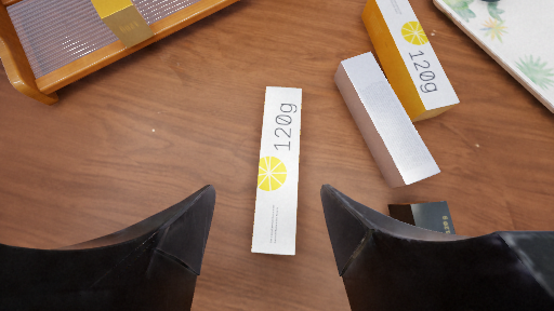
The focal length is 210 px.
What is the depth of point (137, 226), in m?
0.08
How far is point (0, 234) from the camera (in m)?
0.24
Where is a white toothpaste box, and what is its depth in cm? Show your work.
Position in the image: (281, 158)
Endpoints: (273, 253), (284, 87)
Apparent size = sqrt((284 - 273)^2 + (253 - 87)^2) = 166 px
Physical size: about 18.4 cm
Distance = focal length * physical size / apparent size = 210 * 18.4 / 166 = 23.3 cm
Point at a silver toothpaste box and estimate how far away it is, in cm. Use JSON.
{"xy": [405, 165], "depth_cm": 22.6}
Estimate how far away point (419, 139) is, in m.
0.23
